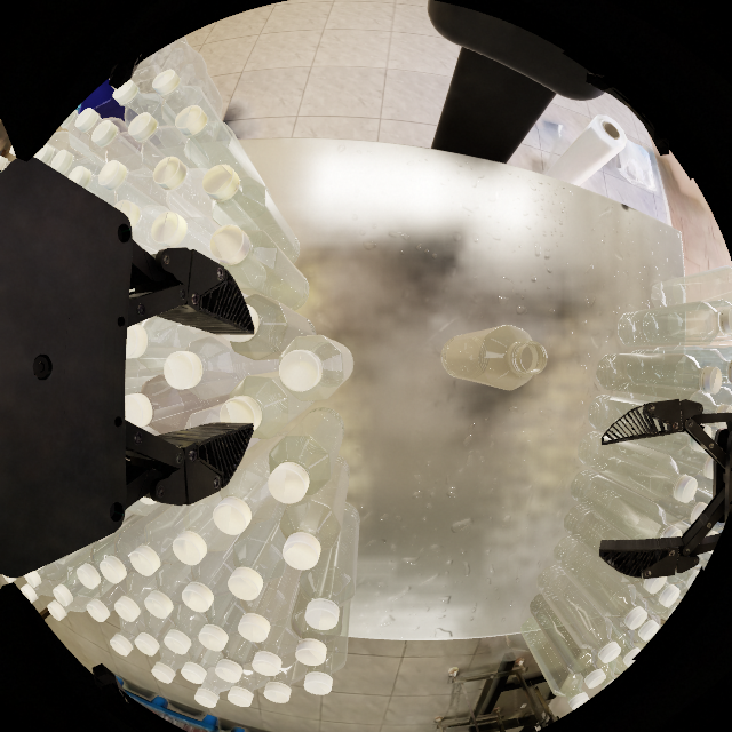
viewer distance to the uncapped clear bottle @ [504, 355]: 26.0 cm
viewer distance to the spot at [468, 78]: 36.2 cm
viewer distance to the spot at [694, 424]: 16.6 cm
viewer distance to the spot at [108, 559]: 24.7 cm
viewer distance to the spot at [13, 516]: 3.3 cm
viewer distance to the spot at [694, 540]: 14.5 cm
